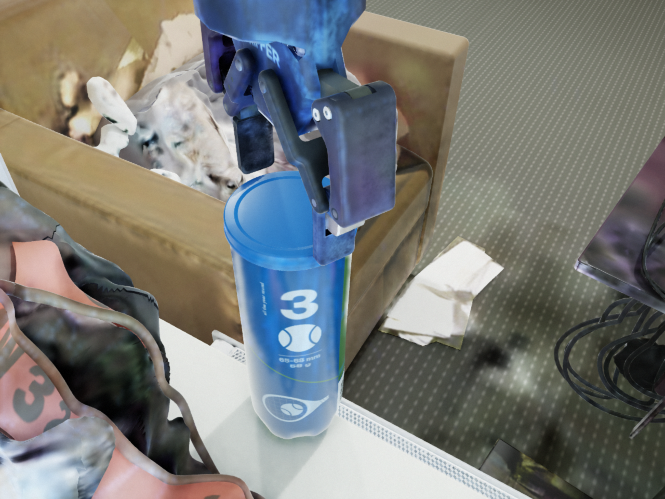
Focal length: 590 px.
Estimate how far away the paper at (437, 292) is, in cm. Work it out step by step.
Physical size ≈ 18.1 cm
Endpoints: (412, 279), (470, 310)
Apparent size = √((470 − 412)² + (310 − 279)²) = 66 px
Distance = focal length × physical size ÷ apparent size = 590 × 18.1 ÷ 66 = 161.8 cm
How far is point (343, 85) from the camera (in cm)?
23.8
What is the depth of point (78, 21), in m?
1.047
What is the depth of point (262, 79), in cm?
26.3
